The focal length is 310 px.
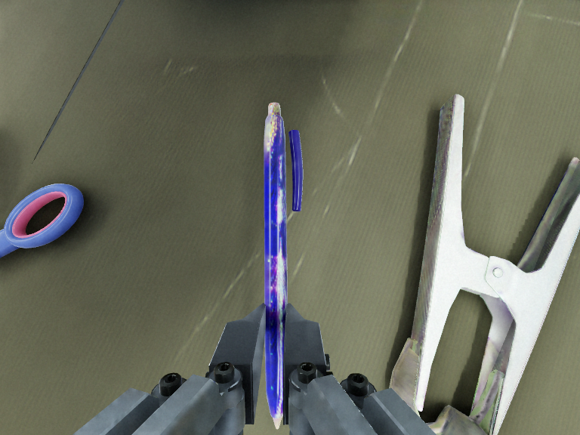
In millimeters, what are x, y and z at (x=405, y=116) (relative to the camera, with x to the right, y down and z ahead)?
(82, -72, 222)

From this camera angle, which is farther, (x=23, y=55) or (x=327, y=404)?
(x=23, y=55)

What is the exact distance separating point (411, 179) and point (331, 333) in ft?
0.384

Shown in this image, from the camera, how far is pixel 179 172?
0.213 m

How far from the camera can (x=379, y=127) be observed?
0.220 m

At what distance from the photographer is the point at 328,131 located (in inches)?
8.63

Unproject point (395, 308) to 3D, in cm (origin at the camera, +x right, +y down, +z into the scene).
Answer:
(6.8, 5.9, 20.2)

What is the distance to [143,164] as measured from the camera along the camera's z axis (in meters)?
0.213

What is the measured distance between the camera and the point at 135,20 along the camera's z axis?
230mm

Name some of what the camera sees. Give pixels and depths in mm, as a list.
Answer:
- blue handled scissors (68, 214): 195 mm
- blue pen (276, 245): 145 mm
- metal spring clamp (530, 284): 183 mm

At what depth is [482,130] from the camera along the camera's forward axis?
22.1 centimetres

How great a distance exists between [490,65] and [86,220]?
307mm

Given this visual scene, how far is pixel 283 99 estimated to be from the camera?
222 mm

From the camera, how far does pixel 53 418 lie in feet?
0.618

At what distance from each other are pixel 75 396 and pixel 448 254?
24.4cm

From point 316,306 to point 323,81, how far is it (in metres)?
0.159

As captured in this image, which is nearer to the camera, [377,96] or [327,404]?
[327,404]

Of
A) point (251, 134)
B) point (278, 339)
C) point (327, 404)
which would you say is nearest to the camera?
point (327, 404)
